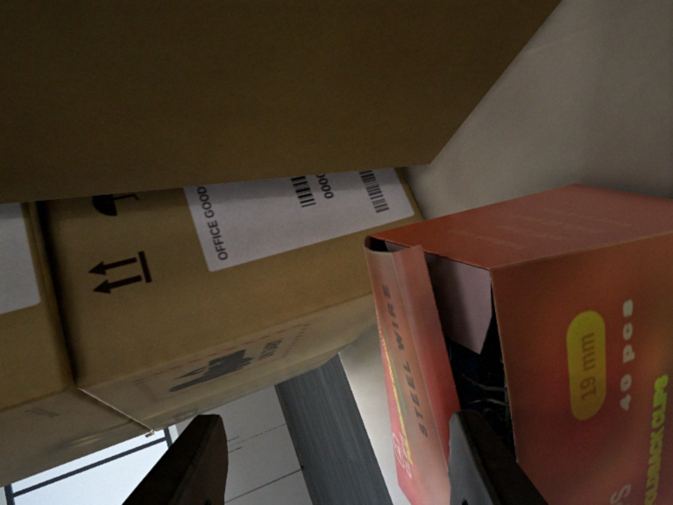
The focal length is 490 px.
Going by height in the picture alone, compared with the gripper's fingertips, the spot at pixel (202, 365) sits higher.
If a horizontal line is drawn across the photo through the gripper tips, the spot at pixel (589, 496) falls below it.
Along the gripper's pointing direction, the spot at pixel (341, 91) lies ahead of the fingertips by 4 inches.
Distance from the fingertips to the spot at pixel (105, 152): 5 inches.
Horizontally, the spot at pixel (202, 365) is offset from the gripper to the left.
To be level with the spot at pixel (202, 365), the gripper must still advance 4 inches.
